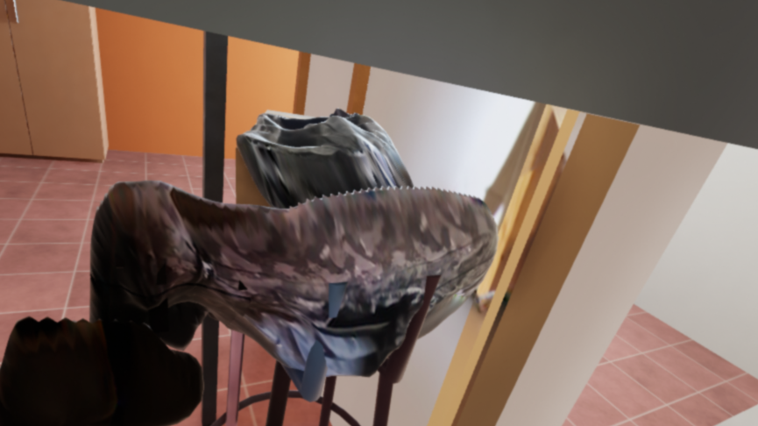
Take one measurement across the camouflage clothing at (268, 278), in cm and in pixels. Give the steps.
Actual span ≈ 49.9 cm
Edges: (90, 275), (481, 283)
Span in the image = √((481 - 90)² + (283 - 275)²) = 391 px
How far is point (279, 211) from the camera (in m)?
0.412
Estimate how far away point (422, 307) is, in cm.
56.1
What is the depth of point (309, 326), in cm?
50.0
